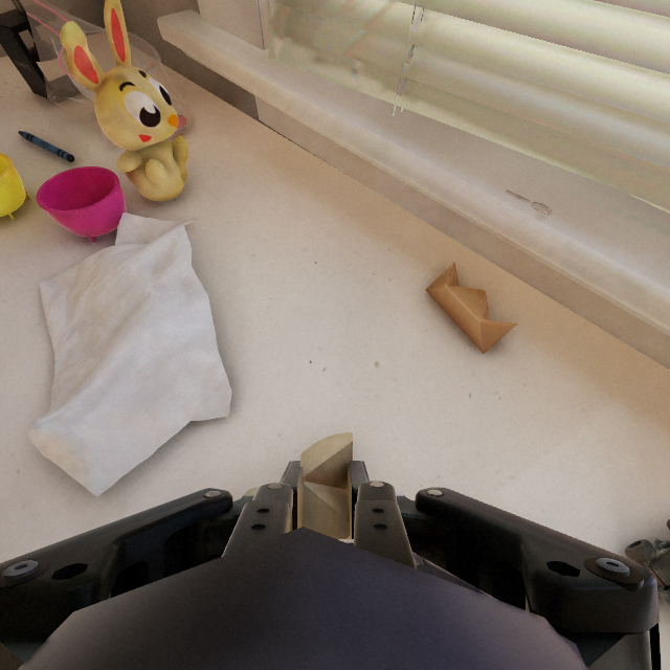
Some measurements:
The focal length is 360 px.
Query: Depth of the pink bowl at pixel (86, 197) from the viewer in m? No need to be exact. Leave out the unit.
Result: 0.31
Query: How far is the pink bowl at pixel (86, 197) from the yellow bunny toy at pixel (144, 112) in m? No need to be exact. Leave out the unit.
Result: 0.10
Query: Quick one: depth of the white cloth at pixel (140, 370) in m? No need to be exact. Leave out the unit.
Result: 0.20
